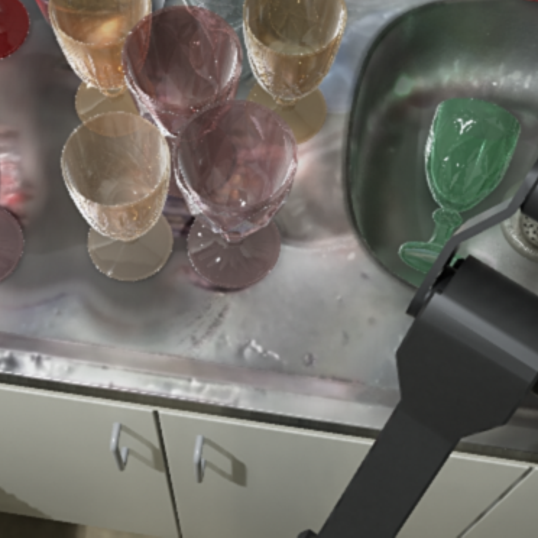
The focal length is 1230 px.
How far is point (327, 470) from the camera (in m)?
1.207
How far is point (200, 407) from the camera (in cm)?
96.3
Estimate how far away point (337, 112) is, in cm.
106.8
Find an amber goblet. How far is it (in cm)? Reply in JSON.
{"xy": [120, 197], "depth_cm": 97.2}
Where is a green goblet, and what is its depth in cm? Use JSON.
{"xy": [466, 169], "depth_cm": 110.8}
